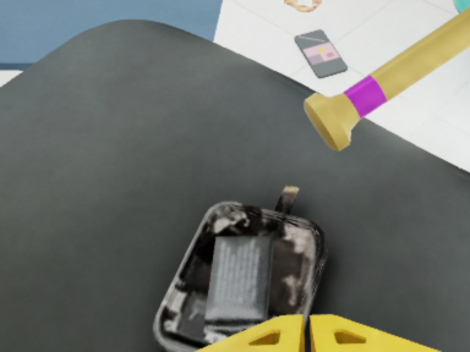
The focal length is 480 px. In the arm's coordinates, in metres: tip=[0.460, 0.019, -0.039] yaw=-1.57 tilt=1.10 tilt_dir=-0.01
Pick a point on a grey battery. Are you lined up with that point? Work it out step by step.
Grey battery: pixel (233, 286)
Spot straight below the gripper: below the image
Gap right in the image ≈ -0.018 m
Gap up in the image ≈ 0.018 m
Image right, in the arm's axes = (cos(yaw), sin(yaw)) = (cos(-1.57), sin(-1.57)) = (0.001, -1.000)
Image up, in the arm's axes = (-sin(yaw), cos(yaw)) = (1.000, 0.001)
Move = gap right × image right + gap up × image up = -0.018 × (0.001, -1.000) + 0.018 × (1.000, 0.001) = (0.018, 0.018) m
New position = tip + move = (0.460, 0.019) + (0.018, 0.018) = (0.478, 0.037) m
Distance to move = √(0.018² + 0.018²) = 0.025 m
Lined up (within 0.02 m)? 0.025 ≥ 0.02, so no
